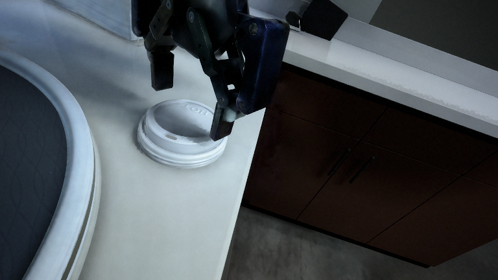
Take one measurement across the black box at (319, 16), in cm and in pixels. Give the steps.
Physical size ≈ 17.2 cm
Opposite edges: (306, 7), (338, 30)
Apparent size = √((338 - 306)² + (30 - 7)²) = 39 px
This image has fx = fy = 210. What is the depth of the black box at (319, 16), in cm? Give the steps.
Distance from the camera = focal length · physical size / apparent size = 210 · 17.2 / 39 = 92.6 cm
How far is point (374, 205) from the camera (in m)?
1.001
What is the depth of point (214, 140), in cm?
18.3
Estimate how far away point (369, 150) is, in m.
0.828
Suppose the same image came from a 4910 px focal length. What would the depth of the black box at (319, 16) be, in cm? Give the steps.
Distance from the camera = focal length · physical size / apparent size = 4910 · 17.2 / 39 = 2165.4 cm
